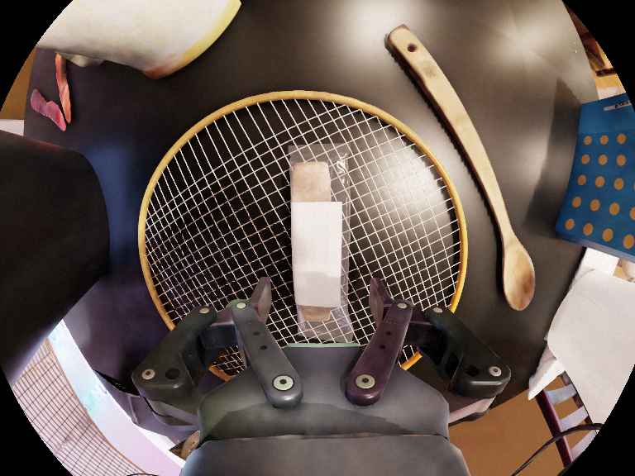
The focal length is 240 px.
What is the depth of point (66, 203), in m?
0.11
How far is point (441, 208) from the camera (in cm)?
17.4
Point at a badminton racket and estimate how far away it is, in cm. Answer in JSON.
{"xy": [301, 95], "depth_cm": 14.4}
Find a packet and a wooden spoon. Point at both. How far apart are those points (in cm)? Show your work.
Packet: pixel (326, 179), depth: about 14.3 cm
Wooden spoon: pixel (459, 126), depth: about 14.6 cm
Offset across the image: about 11.7 cm
Depth offset = 14.6 - 14.3 = 0.3 cm
Distance = sqrt(offset across the image^2 + depth offset^2) = sqrt(11.7^2 + 0.3^2) = 11.7 cm
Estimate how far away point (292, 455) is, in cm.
2.5
